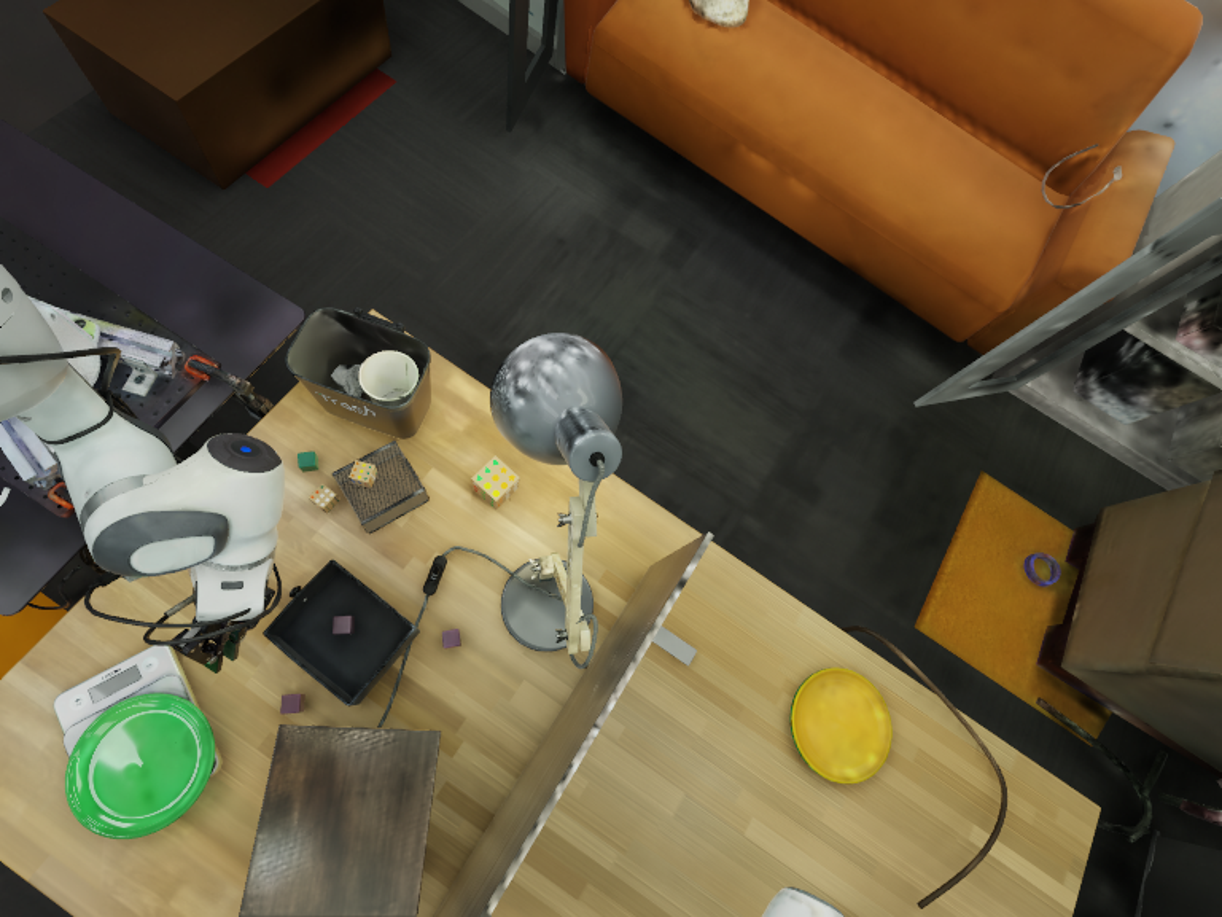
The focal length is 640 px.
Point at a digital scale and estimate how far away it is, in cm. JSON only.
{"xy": [131, 677], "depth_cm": 89.5}
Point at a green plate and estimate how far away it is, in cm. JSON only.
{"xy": [147, 792], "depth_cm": 84.2}
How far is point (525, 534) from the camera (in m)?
1.076
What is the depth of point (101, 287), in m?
1.031
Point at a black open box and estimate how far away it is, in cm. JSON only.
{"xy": [365, 659], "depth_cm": 96.0}
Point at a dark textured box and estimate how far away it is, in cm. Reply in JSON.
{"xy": [387, 492], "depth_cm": 99.8}
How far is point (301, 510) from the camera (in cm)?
102.5
